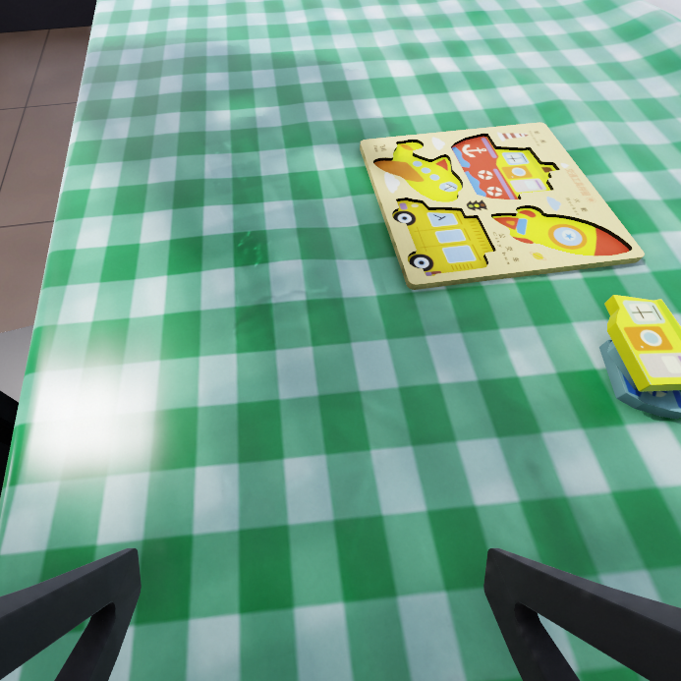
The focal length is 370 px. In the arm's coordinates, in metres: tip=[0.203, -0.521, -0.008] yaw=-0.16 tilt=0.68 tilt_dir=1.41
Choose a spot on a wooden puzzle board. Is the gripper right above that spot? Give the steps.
Wooden puzzle board: pixel (479, 179)
Where the gripper would land: (307, 575)
Gap right in the picture ≈ 0.151 m
Gap up in the picture ≈ 0.306 m
Picture right, in the arm's axes = (cos(yaw), sin(yaw)) = (cos(-0.16), sin(-0.16)) = (0.987, -0.159)
Picture up, in the arm's axes = (-sin(yaw), cos(yaw)) = (0.159, 0.987)
Move = gap right * picture right + gap up * picture up = 0.151 * (0.987, -0.159) + 0.306 * (0.159, 0.987) = (0.198, 0.278) m
New position = tip + move = (0.203, -0.521) + (0.198, 0.278) = (0.401, -0.243) m
Distance to move = sqrt(0.198^2 + 0.278^2) = 0.341 m
Lined up (within 0.02 m)? 0.341 >= 0.02, so no
